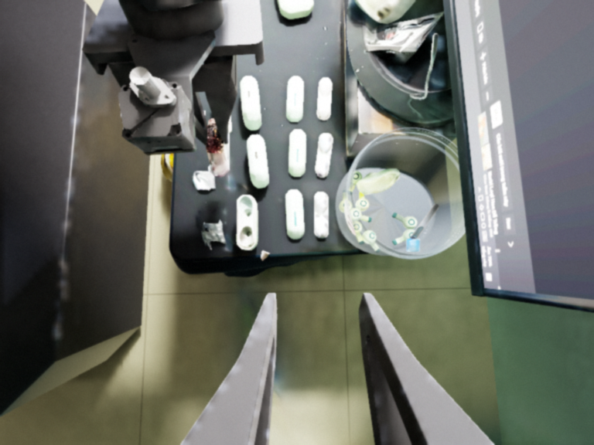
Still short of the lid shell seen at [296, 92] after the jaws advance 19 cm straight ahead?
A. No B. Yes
B.
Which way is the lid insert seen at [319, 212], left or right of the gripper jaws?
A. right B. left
A.
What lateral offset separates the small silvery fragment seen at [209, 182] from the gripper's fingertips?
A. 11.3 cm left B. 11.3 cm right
A.
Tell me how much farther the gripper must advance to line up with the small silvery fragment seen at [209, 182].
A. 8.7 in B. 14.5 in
A.
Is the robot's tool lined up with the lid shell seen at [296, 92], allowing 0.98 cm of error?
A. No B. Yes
A.
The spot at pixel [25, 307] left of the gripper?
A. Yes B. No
A.
